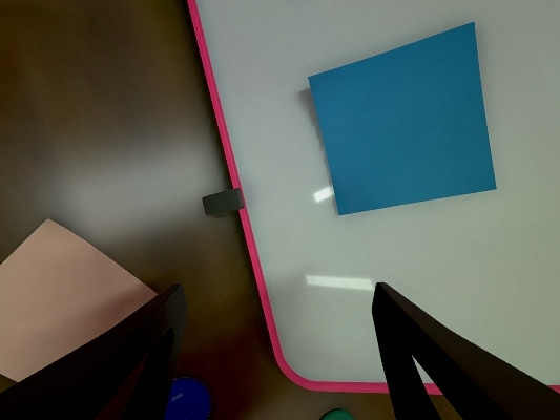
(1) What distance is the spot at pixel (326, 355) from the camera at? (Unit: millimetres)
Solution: 191 millimetres
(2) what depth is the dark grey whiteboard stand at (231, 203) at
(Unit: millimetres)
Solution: 176 millimetres
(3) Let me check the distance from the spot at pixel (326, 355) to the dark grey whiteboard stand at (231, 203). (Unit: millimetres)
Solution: 111 millimetres
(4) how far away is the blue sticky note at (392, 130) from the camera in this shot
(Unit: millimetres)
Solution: 156 millimetres
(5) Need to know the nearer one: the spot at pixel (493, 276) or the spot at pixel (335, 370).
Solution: the spot at pixel (493, 276)
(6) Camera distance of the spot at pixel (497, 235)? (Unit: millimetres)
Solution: 150 millimetres
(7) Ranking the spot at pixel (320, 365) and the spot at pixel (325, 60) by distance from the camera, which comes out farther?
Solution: the spot at pixel (320, 365)
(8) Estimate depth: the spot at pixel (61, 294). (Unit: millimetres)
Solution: 171 millimetres
